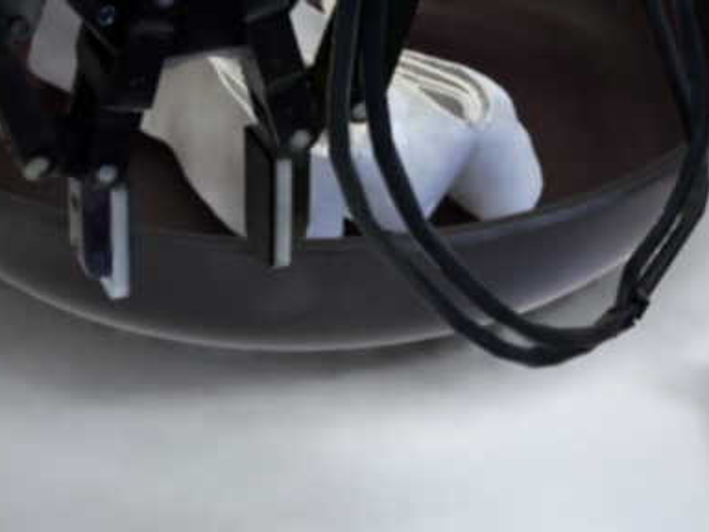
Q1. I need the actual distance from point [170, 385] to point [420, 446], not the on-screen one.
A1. 8.6 cm.

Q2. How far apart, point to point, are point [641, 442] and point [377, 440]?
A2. 8.0 cm.

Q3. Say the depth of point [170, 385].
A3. 109.4 cm.

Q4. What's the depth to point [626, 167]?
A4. 120.8 cm.

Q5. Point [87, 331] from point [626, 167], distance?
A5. 20.6 cm.

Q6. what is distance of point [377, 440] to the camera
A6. 106.5 cm.

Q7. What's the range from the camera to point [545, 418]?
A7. 107.5 cm.

